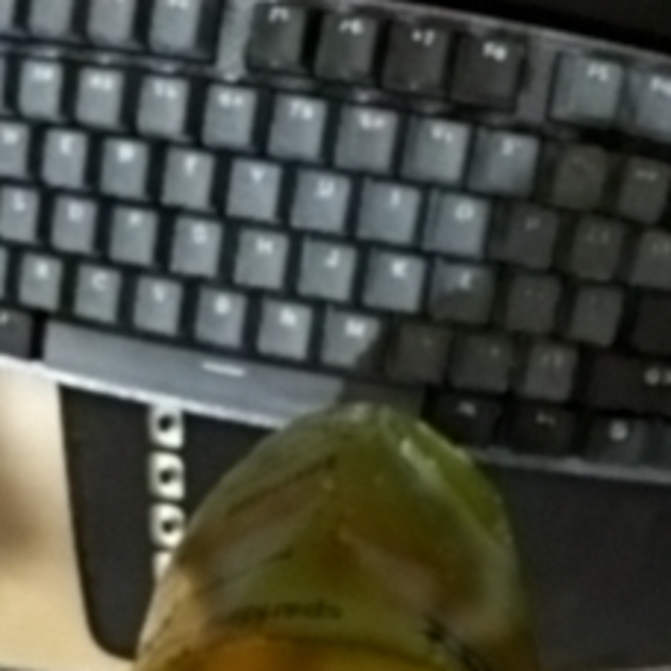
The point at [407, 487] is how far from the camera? about 5.5 in
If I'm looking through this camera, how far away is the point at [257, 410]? about 8.9 in
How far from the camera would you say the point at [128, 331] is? about 9.0 in
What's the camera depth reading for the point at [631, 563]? about 10.3 in
